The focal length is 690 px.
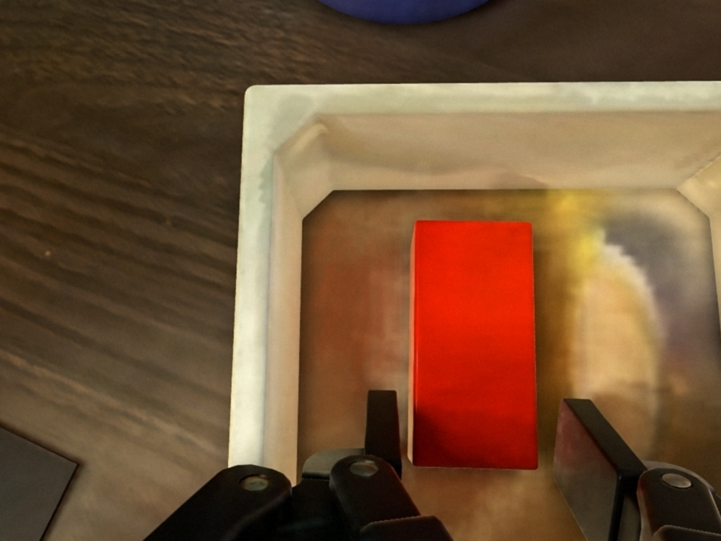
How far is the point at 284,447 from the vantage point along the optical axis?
16.5 centimetres

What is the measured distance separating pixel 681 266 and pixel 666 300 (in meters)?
0.011

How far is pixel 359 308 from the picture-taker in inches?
7.70

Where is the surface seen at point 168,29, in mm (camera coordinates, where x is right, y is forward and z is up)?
(-62, 222, 78)

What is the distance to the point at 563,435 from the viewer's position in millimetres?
162

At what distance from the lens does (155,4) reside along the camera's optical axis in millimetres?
224

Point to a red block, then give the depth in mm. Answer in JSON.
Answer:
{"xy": [476, 353], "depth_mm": 164}

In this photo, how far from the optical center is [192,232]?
0.685ft

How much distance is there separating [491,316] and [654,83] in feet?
0.207

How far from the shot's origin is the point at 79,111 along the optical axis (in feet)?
0.713

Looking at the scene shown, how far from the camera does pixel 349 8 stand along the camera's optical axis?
217mm

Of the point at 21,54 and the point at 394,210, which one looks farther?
the point at 21,54

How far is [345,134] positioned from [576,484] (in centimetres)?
9.5

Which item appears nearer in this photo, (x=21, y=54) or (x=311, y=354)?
(x=311, y=354)

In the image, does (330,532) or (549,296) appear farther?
(549,296)

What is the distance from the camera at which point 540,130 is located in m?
0.159

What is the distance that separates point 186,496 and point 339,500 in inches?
3.74

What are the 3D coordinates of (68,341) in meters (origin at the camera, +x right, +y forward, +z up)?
(-0.086, 0.203, -0.021)
